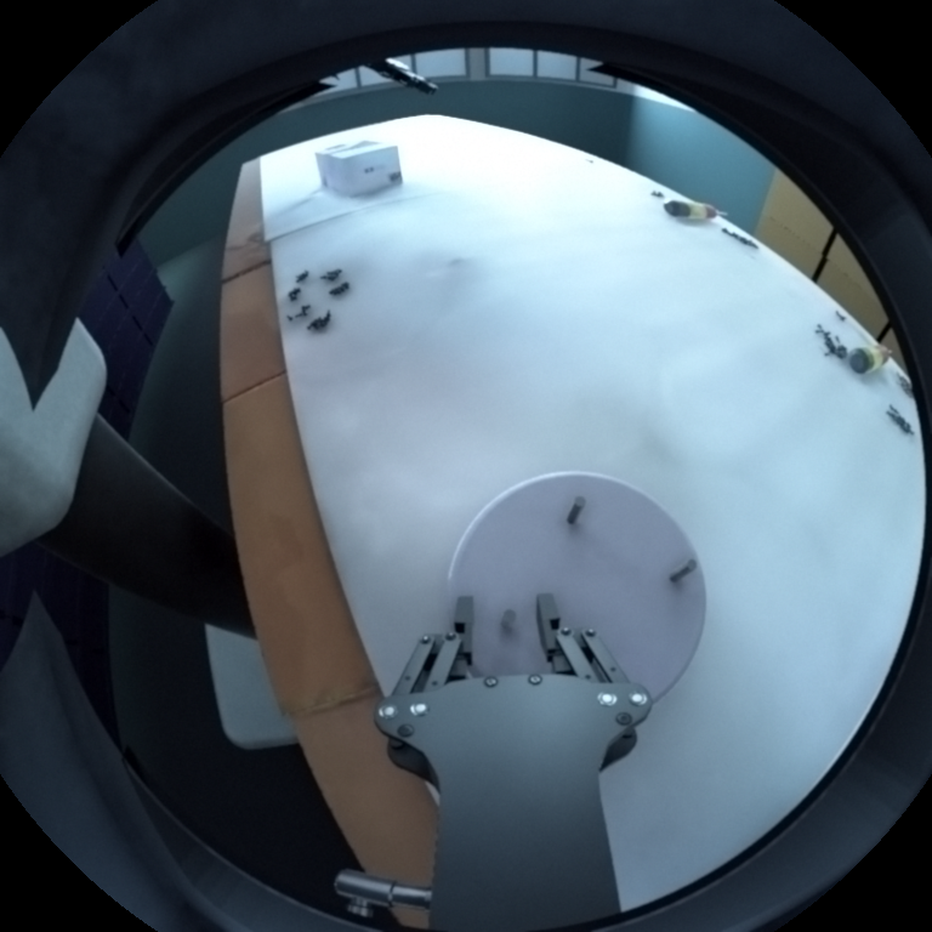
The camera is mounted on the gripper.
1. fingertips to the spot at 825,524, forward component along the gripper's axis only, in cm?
approx. 8.7 cm
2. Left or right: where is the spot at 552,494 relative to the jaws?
right
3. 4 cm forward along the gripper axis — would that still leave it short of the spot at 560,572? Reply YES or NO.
NO
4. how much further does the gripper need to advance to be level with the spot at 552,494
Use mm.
approx. 64 mm
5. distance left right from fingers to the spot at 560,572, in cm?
right: 3.1 cm
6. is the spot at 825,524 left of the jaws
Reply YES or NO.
NO
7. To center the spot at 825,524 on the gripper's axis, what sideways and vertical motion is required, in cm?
right: 31.7 cm and down: 1.1 cm
